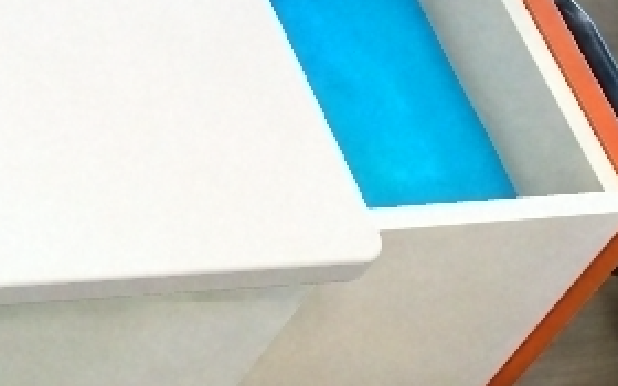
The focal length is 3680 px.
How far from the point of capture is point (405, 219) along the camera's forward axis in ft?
2.888

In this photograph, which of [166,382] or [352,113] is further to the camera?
[352,113]

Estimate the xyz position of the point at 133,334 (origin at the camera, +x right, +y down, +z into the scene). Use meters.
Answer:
(-0.040, 0.032, 0.844)

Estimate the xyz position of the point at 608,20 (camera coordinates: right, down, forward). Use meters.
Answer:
(0.089, -0.051, 1.099)

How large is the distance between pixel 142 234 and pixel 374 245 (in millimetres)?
61

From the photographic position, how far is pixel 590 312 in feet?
3.342

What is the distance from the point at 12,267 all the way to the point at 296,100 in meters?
0.102

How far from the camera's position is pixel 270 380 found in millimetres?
920

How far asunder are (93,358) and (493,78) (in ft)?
0.521

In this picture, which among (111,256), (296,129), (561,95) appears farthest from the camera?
(561,95)

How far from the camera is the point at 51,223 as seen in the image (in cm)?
80.2

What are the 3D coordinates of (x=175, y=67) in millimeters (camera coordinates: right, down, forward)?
(-31, -29, 850)

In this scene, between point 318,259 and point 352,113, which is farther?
point 352,113

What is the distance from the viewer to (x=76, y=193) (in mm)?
811

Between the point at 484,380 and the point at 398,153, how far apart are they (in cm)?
7.4

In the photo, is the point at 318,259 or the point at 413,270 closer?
the point at 318,259

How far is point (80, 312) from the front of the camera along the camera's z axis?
2.707ft

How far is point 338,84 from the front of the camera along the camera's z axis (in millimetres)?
943

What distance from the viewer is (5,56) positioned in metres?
0.827

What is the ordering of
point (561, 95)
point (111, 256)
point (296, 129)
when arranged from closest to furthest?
point (111, 256) → point (296, 129) → point (561, 95)

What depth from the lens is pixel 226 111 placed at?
84.9 centimetres

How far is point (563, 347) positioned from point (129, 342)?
0.637ft
